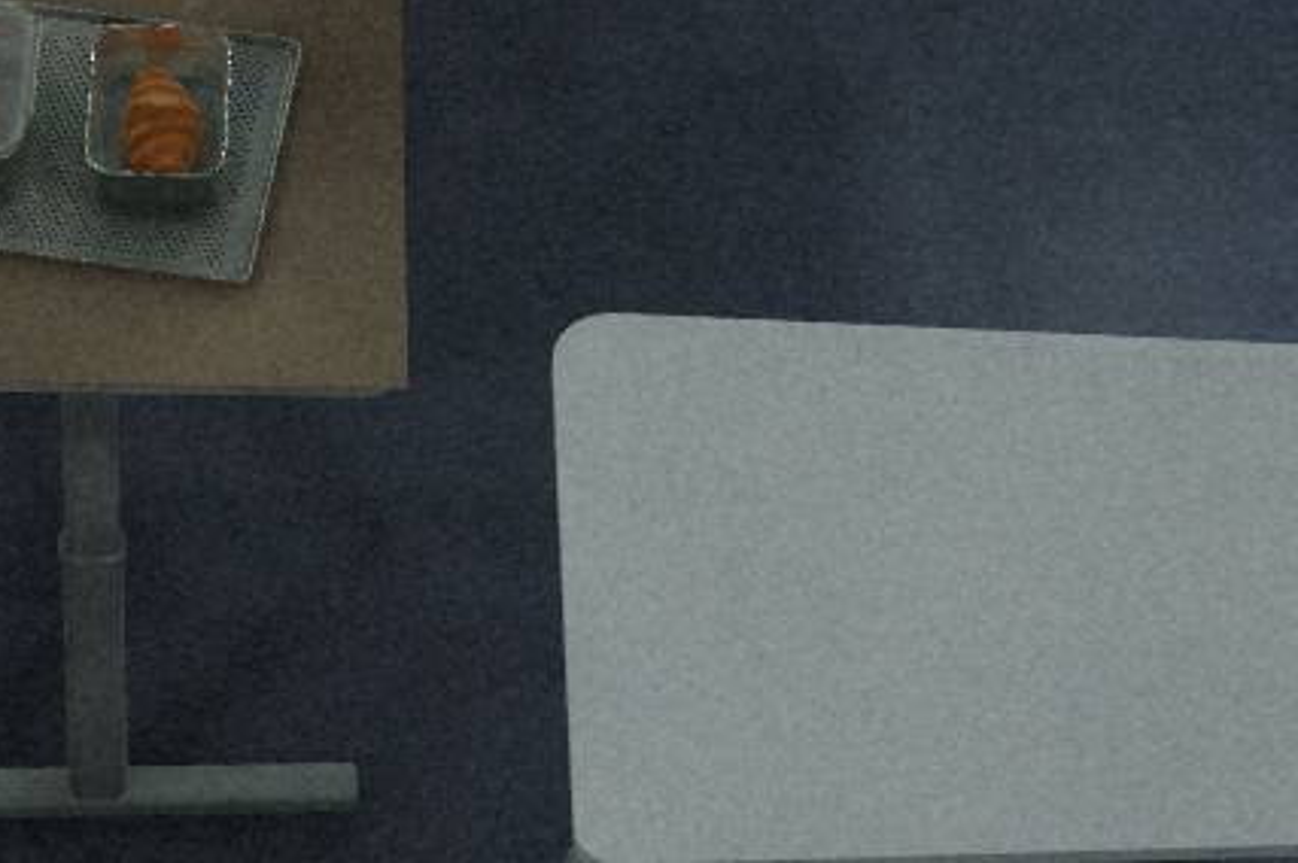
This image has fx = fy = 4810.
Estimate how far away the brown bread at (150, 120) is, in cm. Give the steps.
True span ~ 6.9 cm
Edge pixels: (124, 120), (200, 120)
Span in the image = 200 - 124 = 76 px
Depth = focal length * true span / span in the image = 4810 * 6.9 / 76 = 436.7 cm
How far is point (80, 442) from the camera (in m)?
4.525
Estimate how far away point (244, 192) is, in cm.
438.0
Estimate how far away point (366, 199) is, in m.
4.387
